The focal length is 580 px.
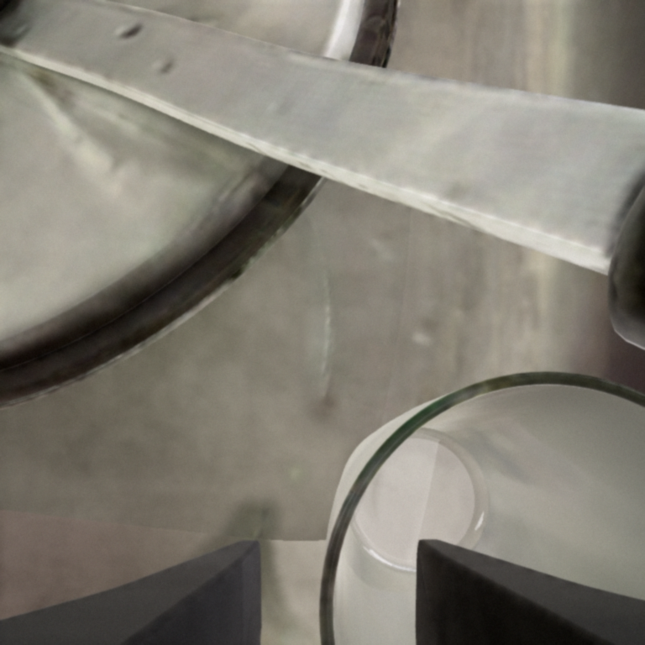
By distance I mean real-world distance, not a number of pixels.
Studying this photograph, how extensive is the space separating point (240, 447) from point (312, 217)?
8.4 centimetres

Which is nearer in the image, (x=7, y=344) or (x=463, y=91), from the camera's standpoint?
(x=463, y=91)

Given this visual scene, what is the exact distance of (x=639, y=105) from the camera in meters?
0.162

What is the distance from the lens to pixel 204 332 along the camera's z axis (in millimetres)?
201

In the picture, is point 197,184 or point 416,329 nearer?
point 197,184

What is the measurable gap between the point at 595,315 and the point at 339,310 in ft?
0.266

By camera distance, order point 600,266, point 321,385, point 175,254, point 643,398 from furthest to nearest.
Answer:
point 321,385, point 175,254, point 643,398, point 600,266

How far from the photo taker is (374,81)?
0.263ft

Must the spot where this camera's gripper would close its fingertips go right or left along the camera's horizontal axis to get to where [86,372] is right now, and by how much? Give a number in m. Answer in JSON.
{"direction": "left", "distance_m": 0.048}

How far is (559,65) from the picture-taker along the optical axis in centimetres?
20.0

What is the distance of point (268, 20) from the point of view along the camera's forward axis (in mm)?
121

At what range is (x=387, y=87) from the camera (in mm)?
78

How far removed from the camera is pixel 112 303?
11.0 centimetres

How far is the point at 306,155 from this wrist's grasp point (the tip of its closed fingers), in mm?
58

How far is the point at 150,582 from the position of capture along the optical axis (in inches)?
1.75

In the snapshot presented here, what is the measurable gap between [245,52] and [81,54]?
39 mm

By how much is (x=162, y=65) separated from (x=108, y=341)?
0.167ft

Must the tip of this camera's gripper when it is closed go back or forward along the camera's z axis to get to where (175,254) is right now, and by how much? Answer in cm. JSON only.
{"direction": "forward", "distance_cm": 3.3}

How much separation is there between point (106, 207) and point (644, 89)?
146 millimetres

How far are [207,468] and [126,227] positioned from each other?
108mm

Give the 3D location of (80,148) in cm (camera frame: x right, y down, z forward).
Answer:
(-5.0, -3.6, 12.0)

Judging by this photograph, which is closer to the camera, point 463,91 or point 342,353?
point 463,91

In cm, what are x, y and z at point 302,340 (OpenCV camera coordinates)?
(-0.7, 0.6, 20.1)

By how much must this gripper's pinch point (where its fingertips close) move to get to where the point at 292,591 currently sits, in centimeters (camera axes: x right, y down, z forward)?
(-1.2, 5.3, 11.4)

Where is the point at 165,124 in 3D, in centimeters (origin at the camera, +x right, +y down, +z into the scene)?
(-3.2, -4.0, 11.6)

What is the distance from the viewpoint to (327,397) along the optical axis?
198 mm

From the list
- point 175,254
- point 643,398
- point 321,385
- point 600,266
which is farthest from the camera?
point 321,385
